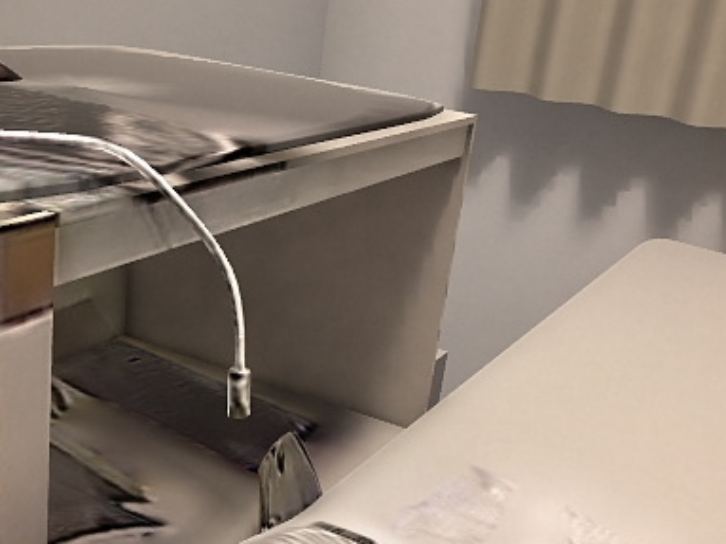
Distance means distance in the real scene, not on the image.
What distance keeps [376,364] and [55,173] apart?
44.3cm

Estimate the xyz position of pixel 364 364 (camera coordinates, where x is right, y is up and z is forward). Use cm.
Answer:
(0.1, -7.2, 78.4)

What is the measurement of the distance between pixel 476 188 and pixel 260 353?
64.8 centimetres

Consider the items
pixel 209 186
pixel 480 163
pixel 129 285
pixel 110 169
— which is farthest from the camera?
pixel 480 163

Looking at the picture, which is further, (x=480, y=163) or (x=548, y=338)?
(x=480, y=163)

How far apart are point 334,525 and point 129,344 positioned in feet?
1.200

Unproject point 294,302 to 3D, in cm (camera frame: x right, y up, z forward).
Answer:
(-5.4, -2.4, 80.0)

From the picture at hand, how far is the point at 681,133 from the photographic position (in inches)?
50.07

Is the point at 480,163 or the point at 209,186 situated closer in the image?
the point at 209,186

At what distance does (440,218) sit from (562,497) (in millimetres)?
214

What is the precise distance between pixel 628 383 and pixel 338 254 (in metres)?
0.258

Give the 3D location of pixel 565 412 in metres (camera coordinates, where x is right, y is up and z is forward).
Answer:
(0.150, -0.104, 0.757)

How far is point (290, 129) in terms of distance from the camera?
1.710 feet

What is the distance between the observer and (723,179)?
49.66 inches

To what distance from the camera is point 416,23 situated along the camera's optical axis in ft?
4.563

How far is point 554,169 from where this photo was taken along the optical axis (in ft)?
4.424

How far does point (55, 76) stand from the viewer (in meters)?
0.598

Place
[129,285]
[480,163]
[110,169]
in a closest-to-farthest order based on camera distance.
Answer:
[110,169], [129,285], [480,163]

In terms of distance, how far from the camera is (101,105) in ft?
1.708

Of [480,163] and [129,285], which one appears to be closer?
[129,285]

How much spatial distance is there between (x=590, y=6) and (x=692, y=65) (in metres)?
0.138

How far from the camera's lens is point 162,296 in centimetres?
85.6

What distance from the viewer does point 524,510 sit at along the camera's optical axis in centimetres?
61.6
